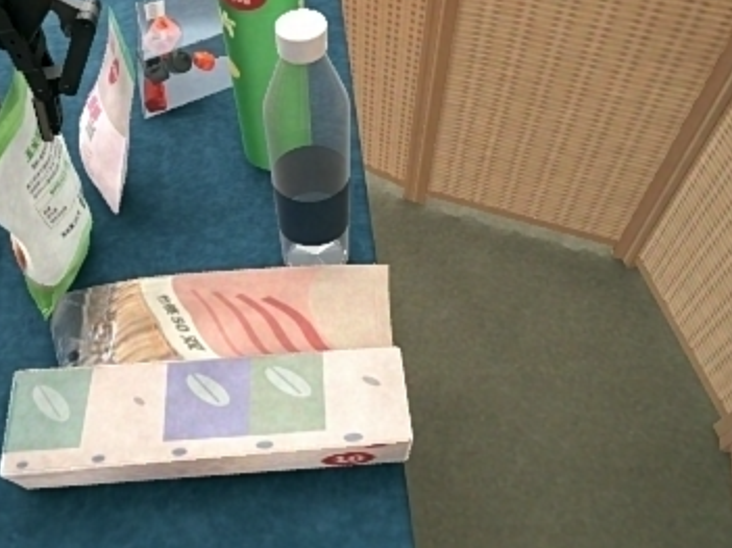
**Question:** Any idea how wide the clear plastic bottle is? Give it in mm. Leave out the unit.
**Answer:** 55

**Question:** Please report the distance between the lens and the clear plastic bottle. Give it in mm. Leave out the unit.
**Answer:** 428

